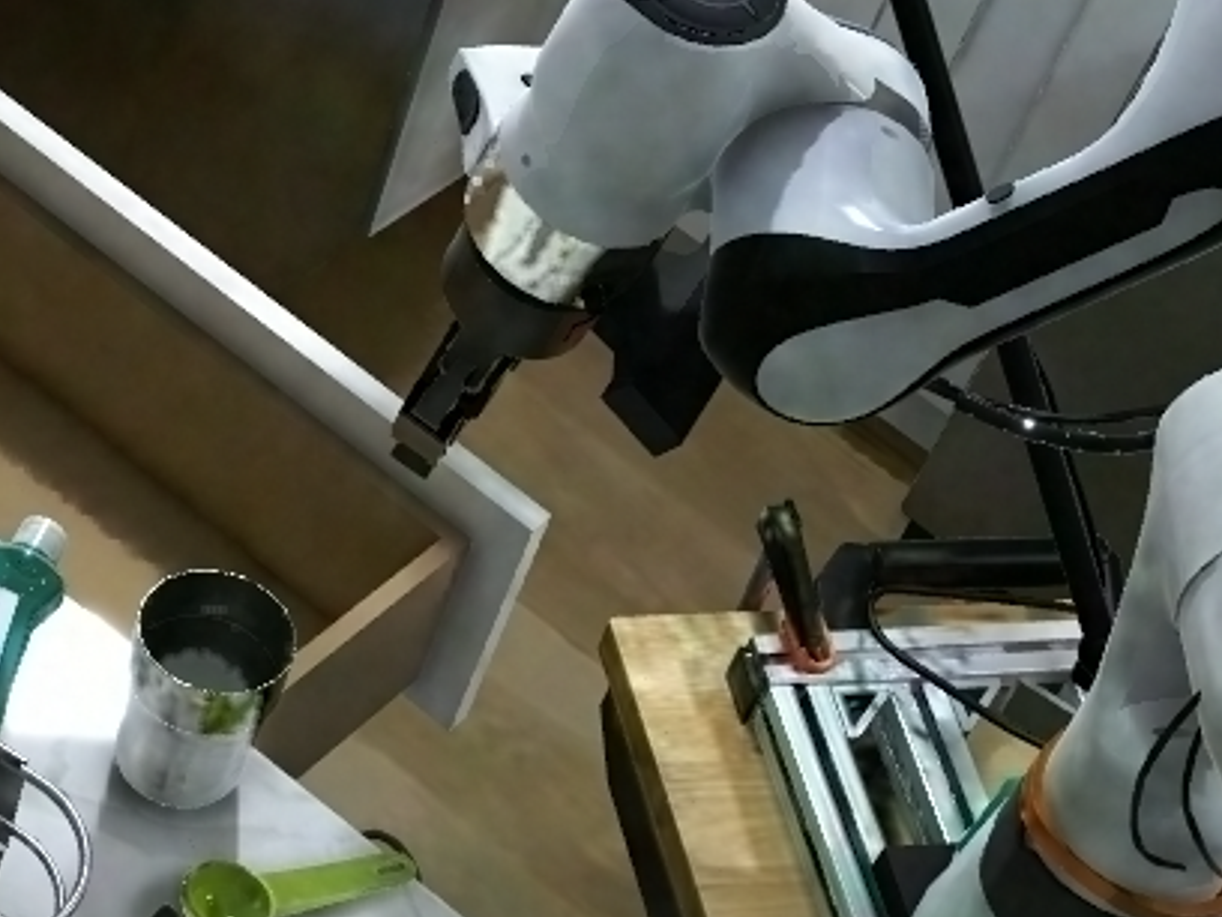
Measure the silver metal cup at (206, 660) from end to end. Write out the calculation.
Real span ≈ 10.7 cm
Endpoints: (139, 791), (248, 579)
Span in pixels = sqrt((248 - 139)^2 + (791 - 579)^2) = 238 px
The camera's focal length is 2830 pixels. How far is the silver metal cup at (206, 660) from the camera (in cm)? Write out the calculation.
Distance = focal length * real span / span in pixels = 2830 * 10.7 / 238 = 127.2 cm
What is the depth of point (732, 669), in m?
1.677
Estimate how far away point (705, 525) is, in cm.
283.7
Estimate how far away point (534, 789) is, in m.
2.556
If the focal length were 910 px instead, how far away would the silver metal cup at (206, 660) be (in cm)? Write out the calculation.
Distance = focal length * real span / span in pixels = 910 * 10.7 / 238 = 40.9 cm
